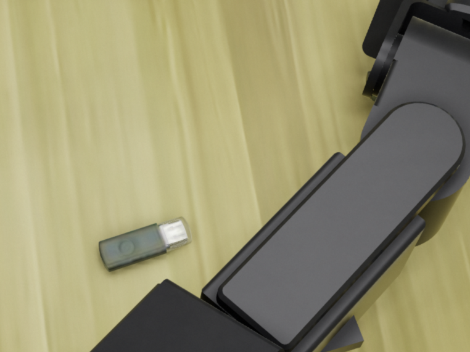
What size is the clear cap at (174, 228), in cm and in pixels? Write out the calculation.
Actual size ≈ 1.7 cm
Endpoints: (171, 218), (180, 247)
Apparent size = √((180 - 171)² + (247 - 218)²) = 30 px
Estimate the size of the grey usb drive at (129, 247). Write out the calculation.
Actual size ≈ 3.8 cm
Endpoints: (100, 258), (162, 237)
Apparent size = √((162 - 100)² + (258 - 237)²) = 65 px
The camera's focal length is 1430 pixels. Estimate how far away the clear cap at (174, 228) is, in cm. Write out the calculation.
Depth = focal length · actual size / apparent size = 1430 · 1.7 / 30 = 81.0 cm
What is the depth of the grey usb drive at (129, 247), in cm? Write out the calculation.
Depth = focal length · actual size / apparent size = 1430 · 3.8 / 65 = 83.6 cm
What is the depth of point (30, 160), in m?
0.844
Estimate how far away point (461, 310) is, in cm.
83.1
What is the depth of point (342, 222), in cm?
66.1
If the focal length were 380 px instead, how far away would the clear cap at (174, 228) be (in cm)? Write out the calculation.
Depth = focal length · actual size / apparent size = 380 · 1.7 / 30 = 21.5 cm
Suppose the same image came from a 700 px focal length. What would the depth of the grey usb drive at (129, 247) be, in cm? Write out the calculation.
Depth = focal length · actual size / apparent size = 700 · 3.8 / 65 = 40.9 cm
